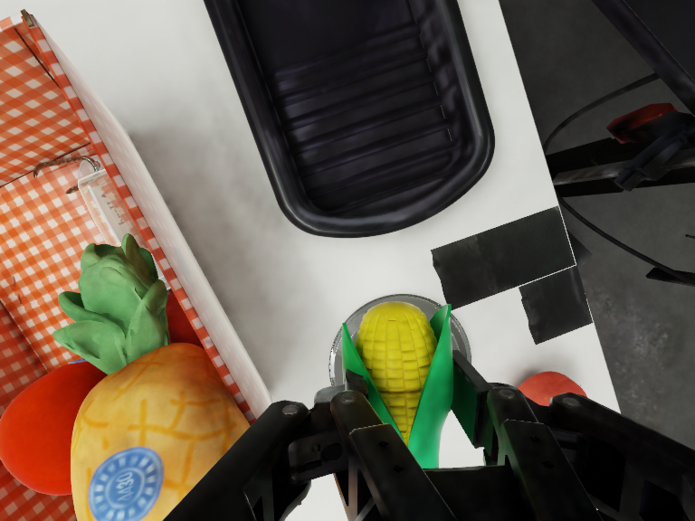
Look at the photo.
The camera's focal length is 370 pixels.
the spot at pixel (381, 451) compared to the spot at pixel (42, 388), nearer:
The spot at pixel (381, 451).
lens-to-spot at pixel (528, 383) distance:
279 millimetres.
the spot at pixel (474, 22) depth from viewpoint:
268 millimetres.
the spot at pixel (192, 502) range from camera:
78 millimetres.
spatial distance the spot at pixel (142, 264) to the spot at pixel (42, 388):
84 millimetres.
the spot at pixel (142, 264) or the spot at pixel (614, 353) nearer camera:
The spot at pixel (142, 264).
